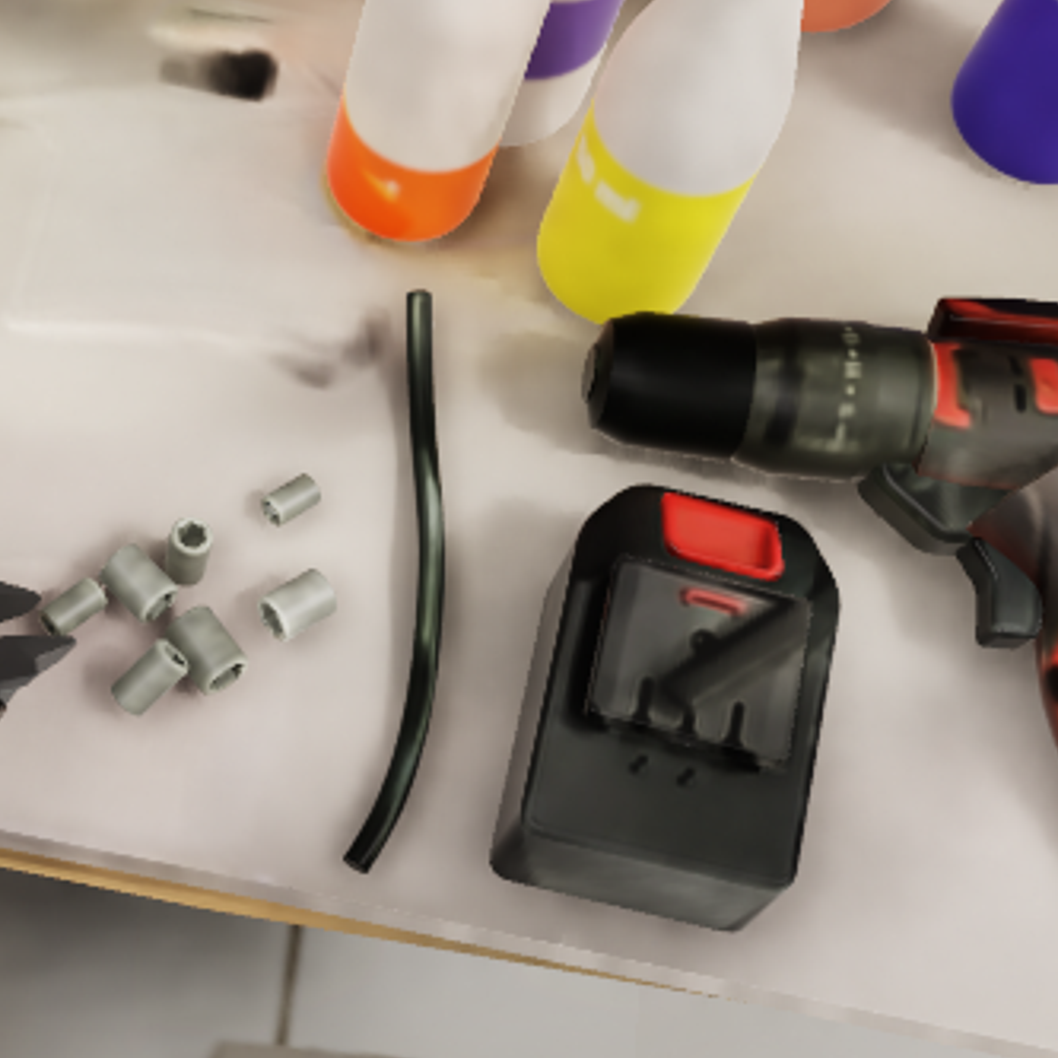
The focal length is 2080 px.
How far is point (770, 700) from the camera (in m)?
0.529
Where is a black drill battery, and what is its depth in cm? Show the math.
Location: (687, 640)
Opposite edges: (633, 911), (721, 498)
Size in pixels = √((721 - 633)² + (911 - 498)²) = 422 px
Physical size ≈ 11.3 cm
Depth = focal length · physical size / size in pixels = 2080 · 11.3 / 422 = 55.7 cm
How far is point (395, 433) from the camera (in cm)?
59.8
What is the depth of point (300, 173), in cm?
63.2
